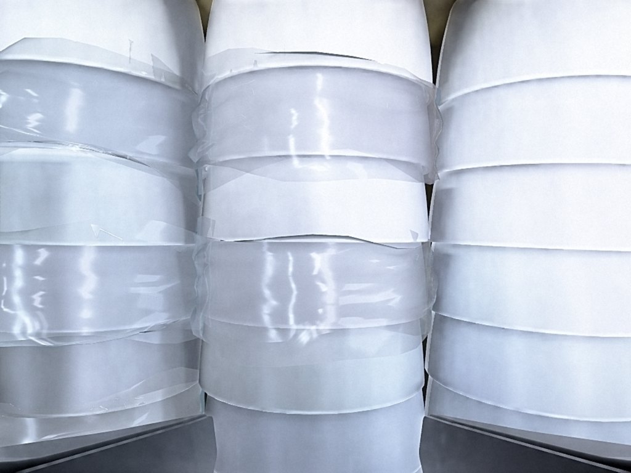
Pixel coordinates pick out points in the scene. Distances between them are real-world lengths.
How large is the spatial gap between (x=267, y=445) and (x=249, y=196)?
0.347 feet

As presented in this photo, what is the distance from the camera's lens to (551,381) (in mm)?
201

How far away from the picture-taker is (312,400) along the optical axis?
0.641 feet

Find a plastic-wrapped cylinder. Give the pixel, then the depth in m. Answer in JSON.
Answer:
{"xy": [260, 303], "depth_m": 0.193}

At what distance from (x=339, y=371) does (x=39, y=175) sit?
0.149m

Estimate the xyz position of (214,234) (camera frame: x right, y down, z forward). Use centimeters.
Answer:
(-4.5, -0.1, 21.3)

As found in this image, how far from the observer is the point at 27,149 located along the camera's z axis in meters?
0.199

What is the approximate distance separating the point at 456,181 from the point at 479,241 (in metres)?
0.033

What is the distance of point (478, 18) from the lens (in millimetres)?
219

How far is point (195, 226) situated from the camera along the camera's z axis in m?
0.242

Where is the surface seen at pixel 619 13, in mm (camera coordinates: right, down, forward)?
(122, -90, 191)

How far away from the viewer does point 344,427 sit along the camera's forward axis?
201mm

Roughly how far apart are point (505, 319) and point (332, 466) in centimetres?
9.7

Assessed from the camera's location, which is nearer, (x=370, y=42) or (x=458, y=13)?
(x=370, y=42)

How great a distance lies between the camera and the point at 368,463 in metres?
0.202

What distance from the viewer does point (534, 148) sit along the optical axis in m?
0.199
